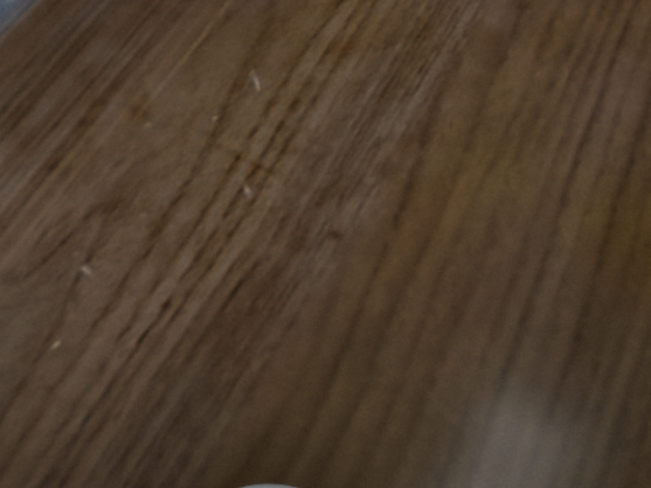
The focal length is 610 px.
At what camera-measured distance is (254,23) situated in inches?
8.43

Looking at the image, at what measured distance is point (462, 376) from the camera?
0.535ft

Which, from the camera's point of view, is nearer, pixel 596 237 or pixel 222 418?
pixel 222 418

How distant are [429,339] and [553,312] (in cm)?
3.4

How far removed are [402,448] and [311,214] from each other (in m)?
0.069

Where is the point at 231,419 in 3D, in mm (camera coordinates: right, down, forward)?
(-24, 45, 157)

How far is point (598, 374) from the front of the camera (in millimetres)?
164

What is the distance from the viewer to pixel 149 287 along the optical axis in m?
0.171

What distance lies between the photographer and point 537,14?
8.54 inches

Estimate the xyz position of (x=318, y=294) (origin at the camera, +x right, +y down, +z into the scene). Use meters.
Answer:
(-0.002, 0.014, 0.172)

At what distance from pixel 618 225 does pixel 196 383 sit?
0.126 metres

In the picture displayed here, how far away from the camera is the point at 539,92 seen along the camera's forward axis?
0.664ft

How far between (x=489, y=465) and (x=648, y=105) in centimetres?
12.4

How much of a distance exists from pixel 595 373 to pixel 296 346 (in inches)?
3.02

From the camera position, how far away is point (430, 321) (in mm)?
169

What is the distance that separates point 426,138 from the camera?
194 mm

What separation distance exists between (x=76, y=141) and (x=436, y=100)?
11.8 cm

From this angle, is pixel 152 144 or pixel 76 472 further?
pixel 152 144

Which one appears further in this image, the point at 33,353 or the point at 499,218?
the point at 499,218

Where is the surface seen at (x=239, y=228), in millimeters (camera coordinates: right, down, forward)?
(-26, -5, 180)

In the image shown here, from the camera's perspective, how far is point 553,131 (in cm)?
19.6
